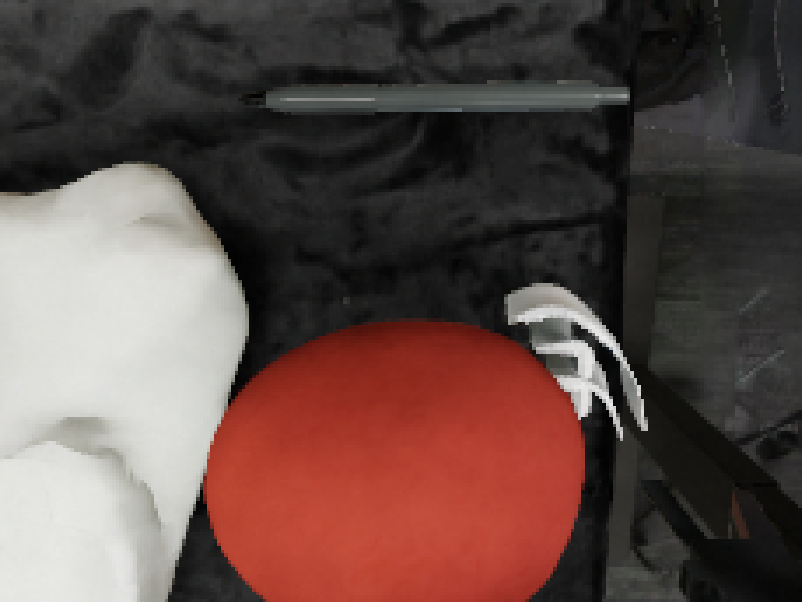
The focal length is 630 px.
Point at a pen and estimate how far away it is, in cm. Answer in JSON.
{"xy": [485, 99], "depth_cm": 23.0}
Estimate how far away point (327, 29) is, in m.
0.236
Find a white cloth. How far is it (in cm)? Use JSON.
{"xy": [54, 334], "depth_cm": 20.0}
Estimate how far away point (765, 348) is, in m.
1.188
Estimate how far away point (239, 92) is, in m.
0.239
